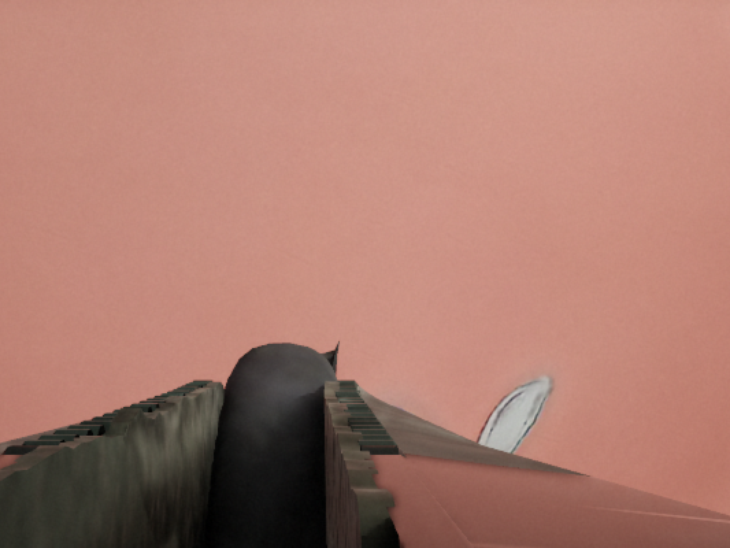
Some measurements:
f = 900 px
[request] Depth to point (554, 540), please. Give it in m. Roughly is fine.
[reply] ~0.03 m.
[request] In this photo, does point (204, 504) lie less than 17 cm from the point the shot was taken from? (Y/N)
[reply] Y.
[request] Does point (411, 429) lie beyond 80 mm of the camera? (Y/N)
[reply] N.
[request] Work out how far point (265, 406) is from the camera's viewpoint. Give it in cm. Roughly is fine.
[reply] ~8 cm.
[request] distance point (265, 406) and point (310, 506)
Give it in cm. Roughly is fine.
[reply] ~1 cm.
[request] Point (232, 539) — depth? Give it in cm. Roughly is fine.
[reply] ~7 cm.
